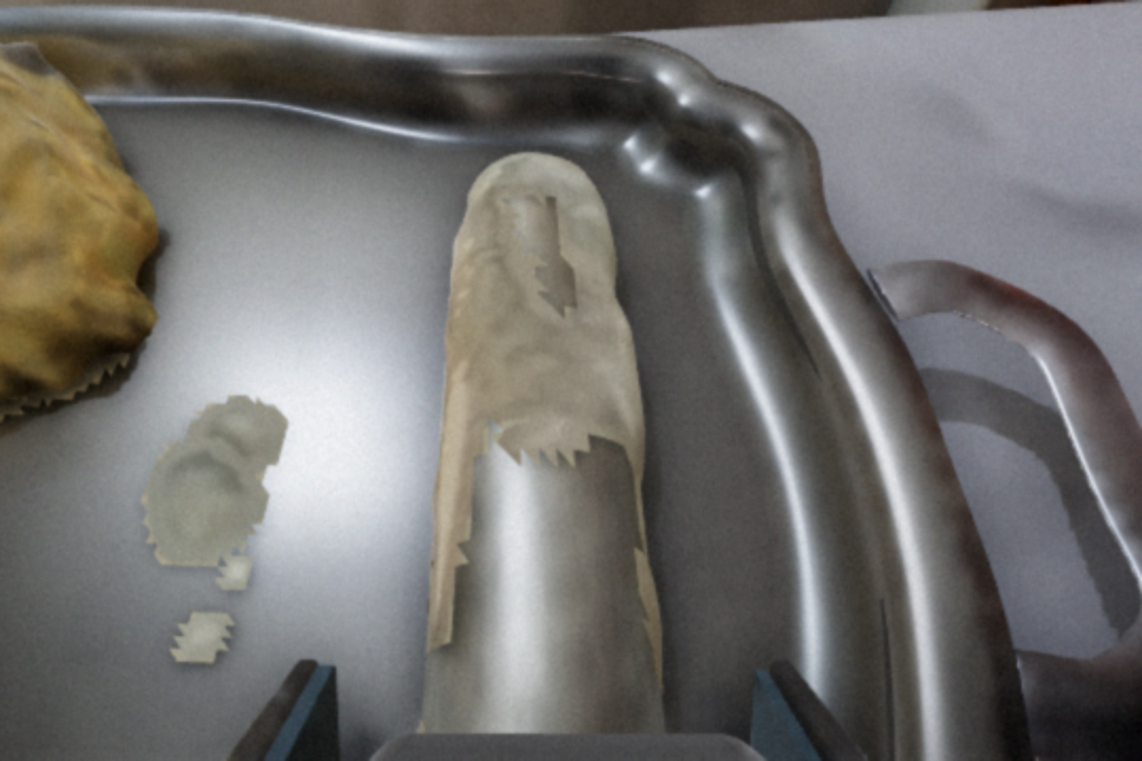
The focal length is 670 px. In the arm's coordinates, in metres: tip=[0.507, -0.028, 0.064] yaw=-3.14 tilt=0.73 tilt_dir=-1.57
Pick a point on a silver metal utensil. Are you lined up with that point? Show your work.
Silver metal utensil: pixel (561, 457)
Where the gripper would land if it went straight down: (542, 731)
Error right in the picture: about 0.004 m
Error up in the picture: about 0.047 m
Picture right, in the arm's axes = (cos(yaw), sin(yaw)) = (cos(-3.14), sin(-3.14)) = (-1.000, -0.002)
Picture up, in the arm's axes = (-sin(yaw), cos(yaw)) = (0.002, -1.000)
Move = error right * picture right + error up * picture up = 0.004 * (-1.000, -0.002) + 0.047 * (0.002, -1.000) = (-0.004, -0.047) m
New position = tip + move = (0.507, -0.028) + (-0.004, -0.047) = (0.503, -0.075) m
Length of the move = sqrt((-0.004)^2 + (-0.047)^2) = 0.047 m
Lined up (within 0.02 m)? 0.047 >= 0.02, so no
